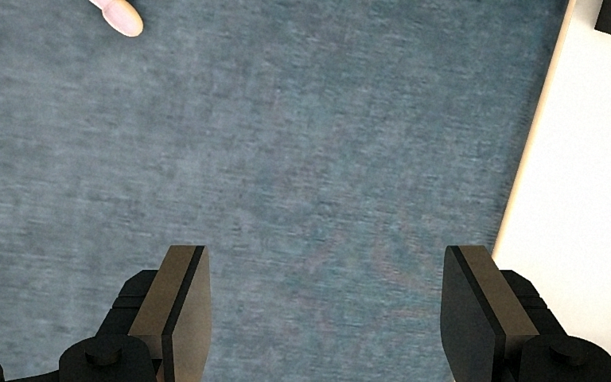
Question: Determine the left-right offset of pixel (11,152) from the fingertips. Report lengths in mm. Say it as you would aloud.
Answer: Left one hundred fifty-three millimetres.

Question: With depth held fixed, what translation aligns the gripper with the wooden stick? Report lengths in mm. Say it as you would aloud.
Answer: Left eighty-seven millimetres, up thirty-two millimetres.

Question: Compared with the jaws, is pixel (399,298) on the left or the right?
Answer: Right.

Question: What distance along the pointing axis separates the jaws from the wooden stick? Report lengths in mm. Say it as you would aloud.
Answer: Two hundred eighteen millimetres.

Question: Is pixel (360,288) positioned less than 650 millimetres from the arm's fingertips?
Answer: Yes.

